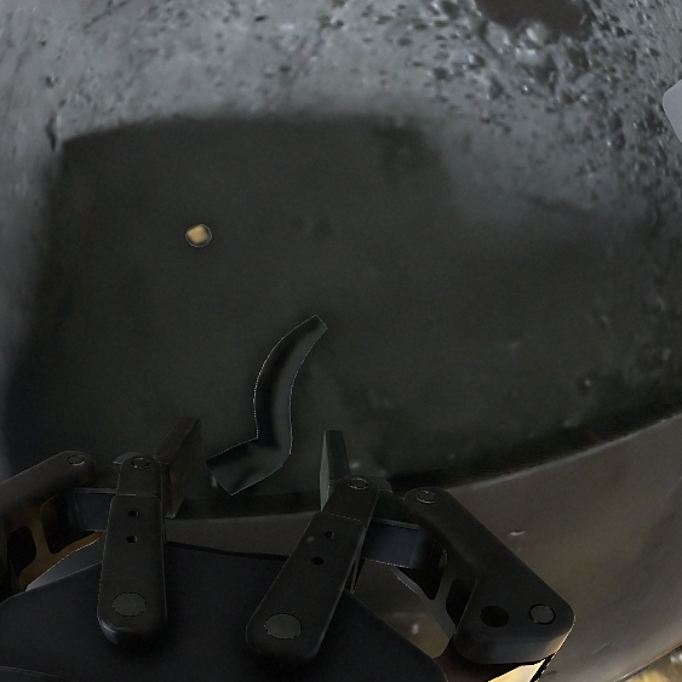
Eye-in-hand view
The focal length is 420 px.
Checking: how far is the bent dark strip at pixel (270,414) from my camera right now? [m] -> 0.212
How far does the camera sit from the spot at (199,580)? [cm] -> 7.2
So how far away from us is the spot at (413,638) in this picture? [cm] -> 24.8
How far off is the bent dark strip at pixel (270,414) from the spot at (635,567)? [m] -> 0.315
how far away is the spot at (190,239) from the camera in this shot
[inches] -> 7.7
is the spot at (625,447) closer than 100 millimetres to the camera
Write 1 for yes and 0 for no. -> 0
